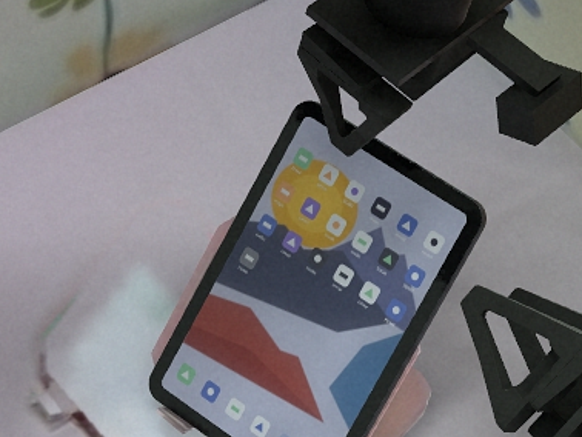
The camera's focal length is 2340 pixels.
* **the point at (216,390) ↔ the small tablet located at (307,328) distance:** 0.07 metres.
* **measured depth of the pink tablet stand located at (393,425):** 1.39 metres.
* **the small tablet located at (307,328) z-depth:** 1.35 metres.
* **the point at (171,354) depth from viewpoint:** 1.39 metres.
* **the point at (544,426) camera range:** 1.24 metres.
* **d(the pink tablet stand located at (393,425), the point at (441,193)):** 0.16 metres.
